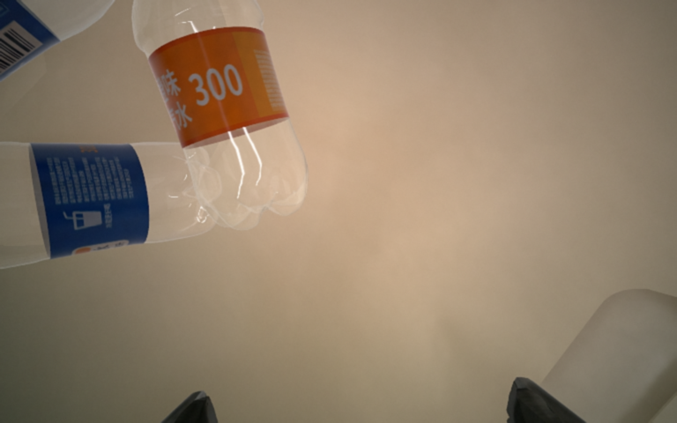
range to the clear plastic bottle at column 226, row 93 (inches): 6.1
further back: pixel column 3, row 40 or pixel column 117, row 167: pixel column 117, row 167
range to pixel column 253, row 90 (inches): 6.4
real distance the clear plastic bottle at column 226, row 93 to pixel column 117, row 167 (inches): 2.8
line length pixel column 41, row 169 to pixel column 253, row 90 (inches): 4.0
